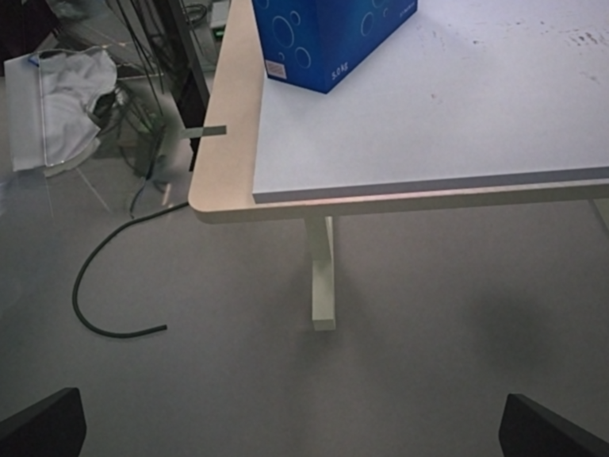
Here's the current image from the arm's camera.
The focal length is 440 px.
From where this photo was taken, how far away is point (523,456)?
It's about 3.8 inches away.
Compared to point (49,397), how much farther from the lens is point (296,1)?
Roughly 16.3 inches farther from the camera.
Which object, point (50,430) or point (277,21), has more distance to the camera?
It would be point (277,21).
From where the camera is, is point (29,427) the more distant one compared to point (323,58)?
No.
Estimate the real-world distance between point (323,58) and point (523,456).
My estimate is 20.8 inches.
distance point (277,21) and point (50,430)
It comes to 21.4 inches.
